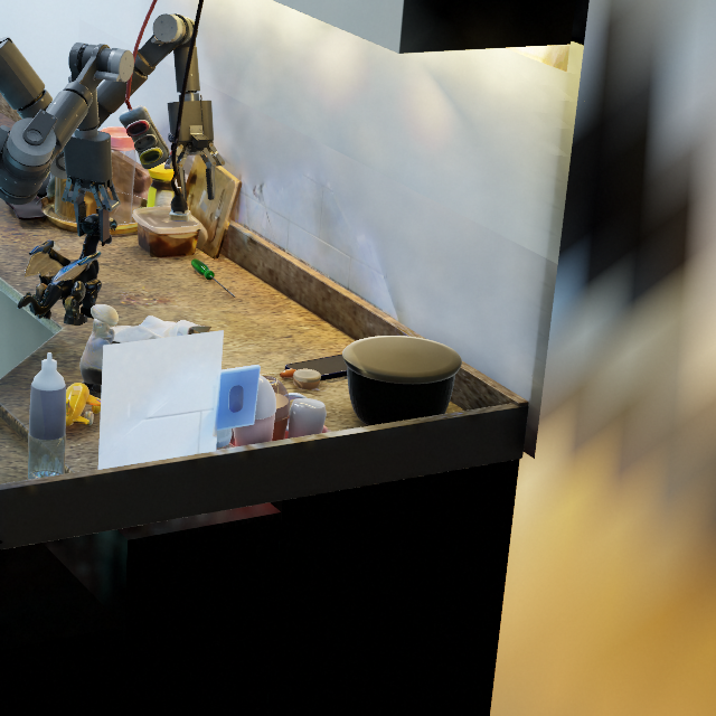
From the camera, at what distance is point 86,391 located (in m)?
3.487

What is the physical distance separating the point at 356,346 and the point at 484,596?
0.497 meters

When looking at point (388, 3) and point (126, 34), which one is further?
point (126, 34)

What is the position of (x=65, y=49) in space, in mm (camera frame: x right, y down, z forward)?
(-704, -741, 4994)

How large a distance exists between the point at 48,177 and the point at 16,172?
142.4 centimetres

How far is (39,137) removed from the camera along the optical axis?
331.5 centimetres

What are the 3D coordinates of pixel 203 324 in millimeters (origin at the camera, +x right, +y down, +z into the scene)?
(-296, -63, 3971)

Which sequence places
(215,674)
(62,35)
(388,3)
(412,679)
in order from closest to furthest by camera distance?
(388,3) < (215,674) < (412,679) < (62,35)

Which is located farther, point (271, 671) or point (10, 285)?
point (10, 285)

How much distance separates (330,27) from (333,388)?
2.353 feet

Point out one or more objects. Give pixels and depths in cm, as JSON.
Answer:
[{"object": "clear bottle", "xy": [46, 414], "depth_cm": 315.0}, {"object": "black toy dragon", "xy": [78, 273], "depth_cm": 373.0}, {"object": "clear lidded tub", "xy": [166, 247], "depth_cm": 432.2}]

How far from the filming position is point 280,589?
11.120ft

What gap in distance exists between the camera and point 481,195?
3.578 metres

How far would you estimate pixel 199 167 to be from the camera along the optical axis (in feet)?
14.541

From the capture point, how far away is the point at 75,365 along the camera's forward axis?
372.2cm

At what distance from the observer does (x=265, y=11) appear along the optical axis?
4.142 m

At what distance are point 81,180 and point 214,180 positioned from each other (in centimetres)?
53.1

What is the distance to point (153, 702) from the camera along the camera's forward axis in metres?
3.332
